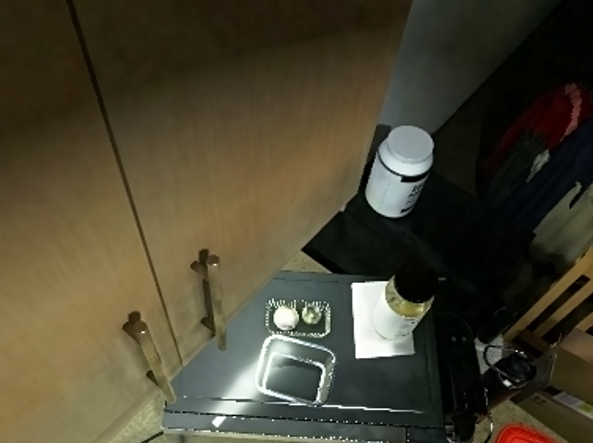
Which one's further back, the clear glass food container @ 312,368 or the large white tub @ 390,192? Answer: The large white tub is the more distant one.
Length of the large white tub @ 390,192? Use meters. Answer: 0.26 m or so.
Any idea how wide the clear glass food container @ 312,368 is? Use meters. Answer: Maybe 0.14 m.
